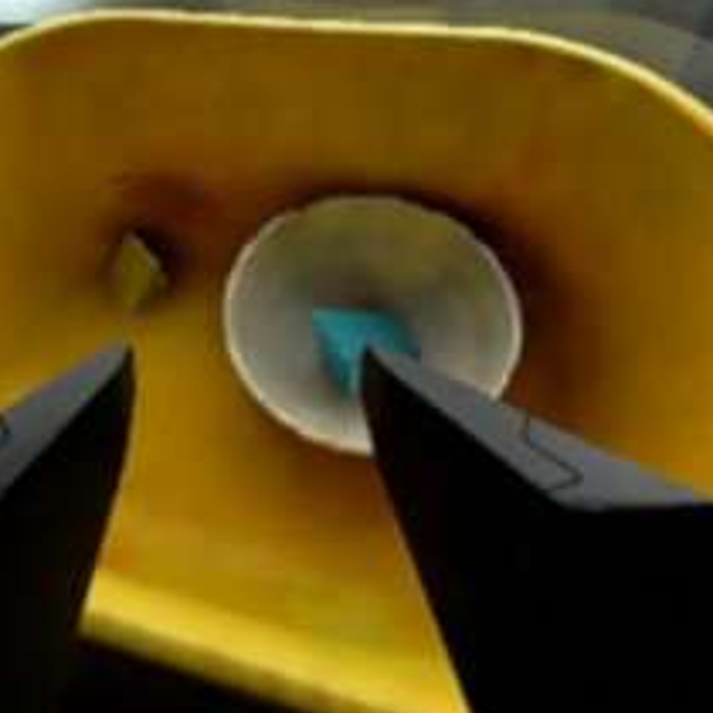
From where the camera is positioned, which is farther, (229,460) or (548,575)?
(229,460)

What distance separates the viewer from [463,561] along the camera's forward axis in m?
0.079

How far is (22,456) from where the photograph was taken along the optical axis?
5.5cm

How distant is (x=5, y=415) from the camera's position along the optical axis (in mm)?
64

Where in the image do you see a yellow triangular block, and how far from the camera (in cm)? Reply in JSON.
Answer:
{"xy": [140, 266], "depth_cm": 27.3}

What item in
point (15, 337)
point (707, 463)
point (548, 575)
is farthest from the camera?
point (15, 337)

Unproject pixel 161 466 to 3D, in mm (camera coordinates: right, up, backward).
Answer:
(-102, -51, -262)

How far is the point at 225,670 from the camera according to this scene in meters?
0.119

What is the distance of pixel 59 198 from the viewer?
9.76 inches

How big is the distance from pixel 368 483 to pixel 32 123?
22.4 centimetres

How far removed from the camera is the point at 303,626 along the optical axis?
0.228m

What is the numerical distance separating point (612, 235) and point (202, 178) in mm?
178

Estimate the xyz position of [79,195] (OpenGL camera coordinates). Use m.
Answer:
(-0.149, 0.087, -0.256)

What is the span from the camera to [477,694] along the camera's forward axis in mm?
80

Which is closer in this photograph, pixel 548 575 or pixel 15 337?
pixel 548 575

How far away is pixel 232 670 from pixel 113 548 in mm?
145

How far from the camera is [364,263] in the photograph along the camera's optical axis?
29.1cm

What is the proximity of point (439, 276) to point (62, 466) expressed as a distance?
236 mm
